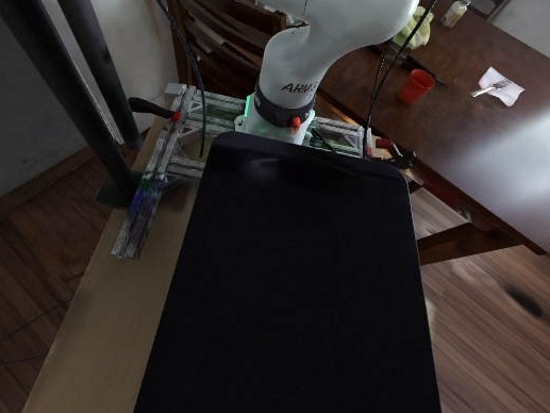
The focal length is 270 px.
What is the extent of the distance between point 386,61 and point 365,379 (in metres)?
0.960

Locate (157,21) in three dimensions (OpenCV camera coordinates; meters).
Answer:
(-0.496, -0.792, 1.008)

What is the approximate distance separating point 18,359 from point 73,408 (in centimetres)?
93.2

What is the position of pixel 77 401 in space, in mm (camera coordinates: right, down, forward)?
(-290, 276, 427)

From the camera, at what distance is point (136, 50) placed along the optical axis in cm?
103.3

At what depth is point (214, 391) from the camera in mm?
261

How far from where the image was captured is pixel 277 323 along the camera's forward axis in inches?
11.42

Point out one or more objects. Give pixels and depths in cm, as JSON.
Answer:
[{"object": "red-orange cup", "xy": [411, 88], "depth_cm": 76.4}, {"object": "pale pink napkin", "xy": [509, 97], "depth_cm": 94.2}]

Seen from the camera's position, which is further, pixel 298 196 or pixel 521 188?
pixel 521 188

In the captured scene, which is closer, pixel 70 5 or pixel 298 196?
pixel 70 5

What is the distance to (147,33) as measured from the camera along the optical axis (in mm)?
1011

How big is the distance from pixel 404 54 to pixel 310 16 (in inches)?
30.75

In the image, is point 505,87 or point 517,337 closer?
point 505,87

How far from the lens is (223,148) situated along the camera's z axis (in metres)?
0.347

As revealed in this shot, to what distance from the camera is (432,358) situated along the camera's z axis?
0.311 m

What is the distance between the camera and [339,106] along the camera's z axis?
78.0 centimetres

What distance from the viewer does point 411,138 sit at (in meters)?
0.775

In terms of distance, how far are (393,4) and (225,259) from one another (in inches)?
13.59
